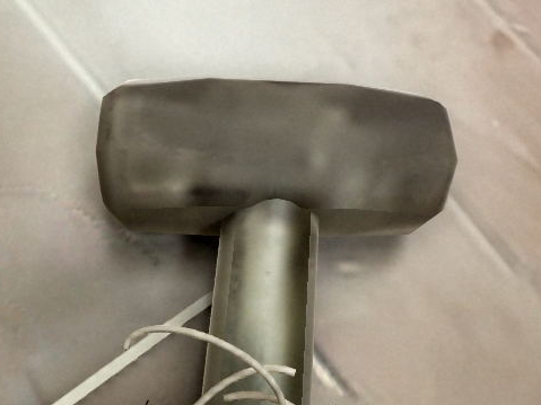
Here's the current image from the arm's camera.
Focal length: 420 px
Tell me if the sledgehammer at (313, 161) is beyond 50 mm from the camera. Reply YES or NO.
YES
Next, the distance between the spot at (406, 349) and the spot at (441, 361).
12 mm
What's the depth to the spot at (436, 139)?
118 mm
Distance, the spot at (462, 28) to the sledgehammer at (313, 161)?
124 mm
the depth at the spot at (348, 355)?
130 mm
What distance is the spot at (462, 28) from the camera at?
190 mm
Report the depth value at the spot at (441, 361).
133 mm
